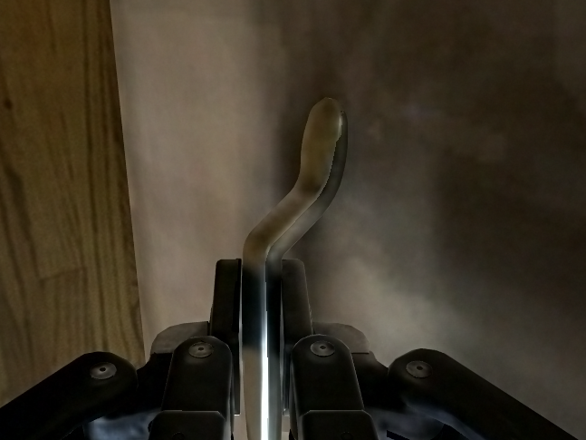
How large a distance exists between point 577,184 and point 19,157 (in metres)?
0.68

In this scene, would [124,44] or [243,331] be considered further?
[124,44]

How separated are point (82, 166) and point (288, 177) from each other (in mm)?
617

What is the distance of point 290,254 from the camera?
18.3 cm

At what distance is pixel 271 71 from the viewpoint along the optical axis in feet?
0.56

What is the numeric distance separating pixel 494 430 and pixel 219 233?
126 mm

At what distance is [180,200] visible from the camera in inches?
9.14

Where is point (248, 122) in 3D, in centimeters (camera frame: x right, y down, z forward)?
(-1.3, -2.8, 18.5)

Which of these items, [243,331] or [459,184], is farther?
[243,331]

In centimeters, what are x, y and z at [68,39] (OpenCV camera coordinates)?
(-24.5, -19.7, 68.5)

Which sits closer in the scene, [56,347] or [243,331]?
[243,331]

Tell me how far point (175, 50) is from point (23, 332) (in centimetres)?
64.7

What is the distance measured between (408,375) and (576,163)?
0.05 meters

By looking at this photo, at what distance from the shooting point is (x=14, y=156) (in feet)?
2.25

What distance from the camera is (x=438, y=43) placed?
12.6 cm

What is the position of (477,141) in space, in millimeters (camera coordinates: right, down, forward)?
(35, -15, 124)

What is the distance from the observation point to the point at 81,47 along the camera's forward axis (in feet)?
2.29

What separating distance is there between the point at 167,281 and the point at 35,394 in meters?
0.15

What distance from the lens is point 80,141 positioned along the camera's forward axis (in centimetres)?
72.8

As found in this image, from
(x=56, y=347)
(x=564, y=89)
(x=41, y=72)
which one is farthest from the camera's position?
(x=56, y=347)

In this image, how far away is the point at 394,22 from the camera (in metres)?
0.13

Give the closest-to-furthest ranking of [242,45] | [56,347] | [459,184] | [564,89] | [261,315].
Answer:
[564,89], [459,184], [261,315], [242,45], [56,347]

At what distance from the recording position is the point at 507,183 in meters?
0.12
